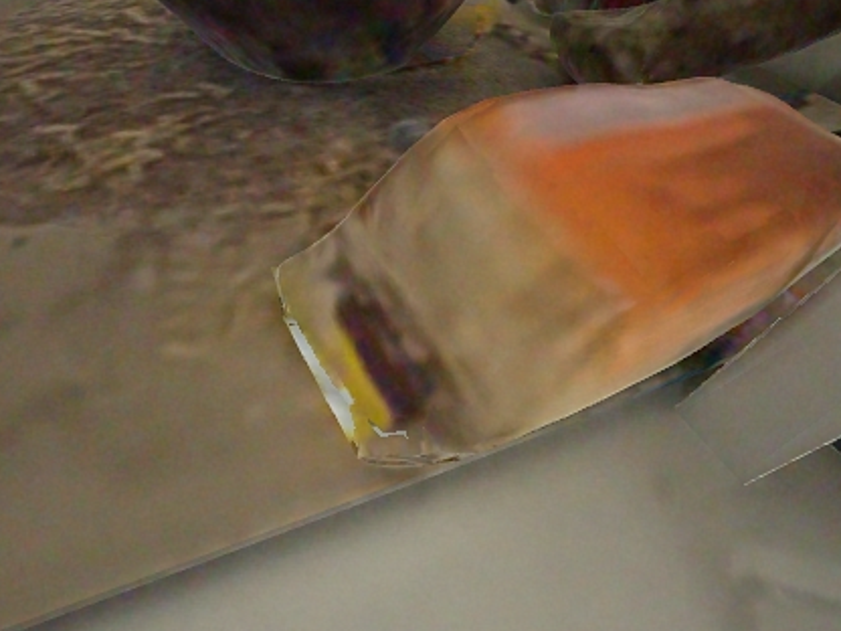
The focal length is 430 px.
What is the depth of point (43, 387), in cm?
7.9
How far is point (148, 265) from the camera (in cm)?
10.0
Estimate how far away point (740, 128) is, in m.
0.07
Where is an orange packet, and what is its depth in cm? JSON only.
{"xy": [472, 328], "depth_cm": 6.6}
